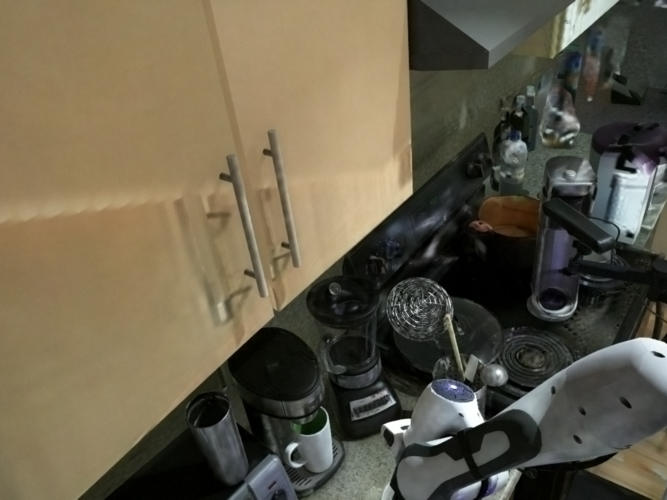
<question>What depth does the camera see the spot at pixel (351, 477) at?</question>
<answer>Around 50.1 inches.</answer>
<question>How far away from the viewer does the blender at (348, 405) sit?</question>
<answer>Around 52.3 inches.</answer>
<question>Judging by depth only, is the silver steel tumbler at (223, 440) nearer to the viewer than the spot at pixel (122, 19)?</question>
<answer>No.</answer>
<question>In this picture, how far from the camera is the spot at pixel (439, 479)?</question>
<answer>Around 30.0 inches.</answer>
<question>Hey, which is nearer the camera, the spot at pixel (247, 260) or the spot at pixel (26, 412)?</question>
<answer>The spot at pixel (26, 412).</answer>
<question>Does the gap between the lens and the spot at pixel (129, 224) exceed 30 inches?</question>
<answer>No.</answer>
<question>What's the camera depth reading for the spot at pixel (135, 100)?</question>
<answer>Around 22.2 inches.</answer>
